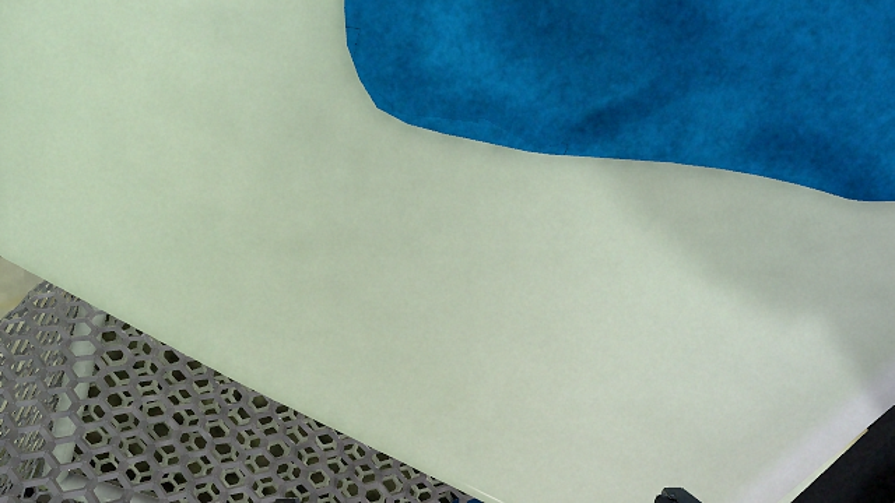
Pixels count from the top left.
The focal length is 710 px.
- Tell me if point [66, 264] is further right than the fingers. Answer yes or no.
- No.
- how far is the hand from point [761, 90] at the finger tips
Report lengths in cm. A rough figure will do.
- 16 cm.
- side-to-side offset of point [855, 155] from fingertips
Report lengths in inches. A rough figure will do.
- Right: 4 in.
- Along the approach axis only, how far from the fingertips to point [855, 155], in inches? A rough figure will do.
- 5 in.
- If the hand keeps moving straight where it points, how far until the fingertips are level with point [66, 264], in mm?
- 128 mm.
